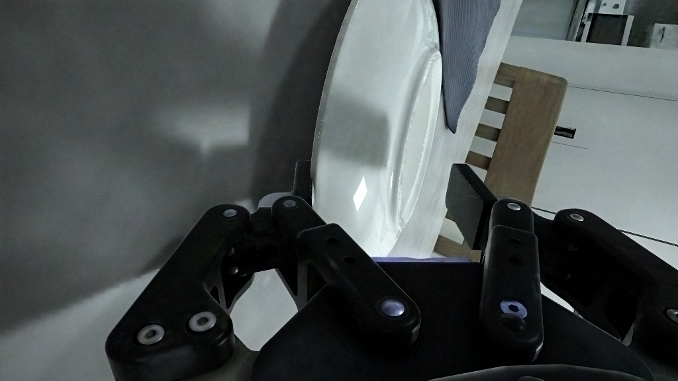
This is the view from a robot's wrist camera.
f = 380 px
Find the real distance, not the image one, between the spot at <499, 186> and the spot at <488, 66>. -> Somewhere around 229 mm.
Find the real distance, not the image one, between the spot at <479, 38> and the spot at <161, 356>. -> Somewhere around 495 mm.
Find the real distance, not the image one, between the spot at <636, 331> and the spot at <55, 333>. -> Somewhere around 144 mm.
the depth at the spot at <161, 356>? -> That's 72 mm.
Depth ordering question: the spot at <636, 331> in front of the spot at <224, 10> relative to the camera? (Y/N) -> Y
How far back from the lens is the spot at <488, 66>? -> Its depth is about 624 mm.
Are the camera and the spot at <479, 38> separated by more than 1000 mm? (Y/N) -> N
closer to camera: the spot at <55, 333> or the spot at <499, 186>? -> The spot at <55, 333> sits closer.
